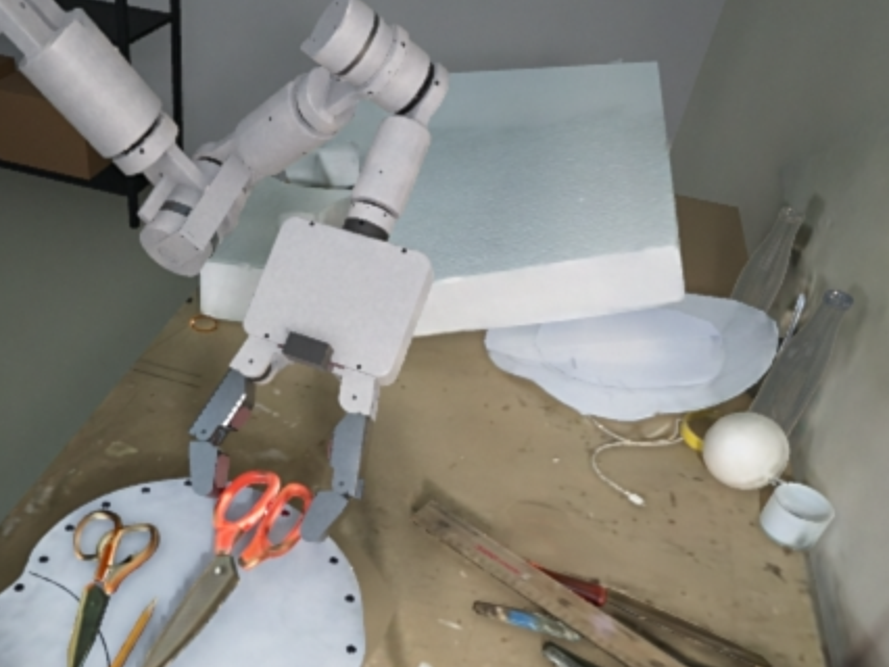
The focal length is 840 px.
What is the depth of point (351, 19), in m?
0.751
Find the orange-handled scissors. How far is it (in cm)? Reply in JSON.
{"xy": [213, 578], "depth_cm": 73.7}
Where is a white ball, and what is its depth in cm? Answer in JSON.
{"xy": [752, 442], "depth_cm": 102.8}
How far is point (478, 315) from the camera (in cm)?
114.2
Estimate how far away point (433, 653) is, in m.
0.856
